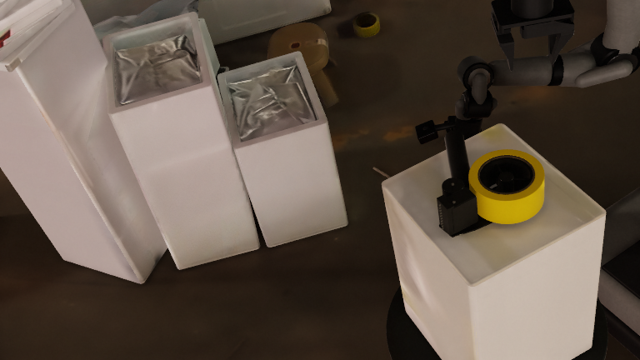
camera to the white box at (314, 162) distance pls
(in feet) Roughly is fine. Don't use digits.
Seven feet.
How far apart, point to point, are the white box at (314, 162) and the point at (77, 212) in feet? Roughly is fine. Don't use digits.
Two feet.
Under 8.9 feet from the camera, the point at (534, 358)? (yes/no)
Yes.
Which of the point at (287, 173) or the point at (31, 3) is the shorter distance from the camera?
The point at (31, 3).
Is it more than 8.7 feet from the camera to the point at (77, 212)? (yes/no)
No.
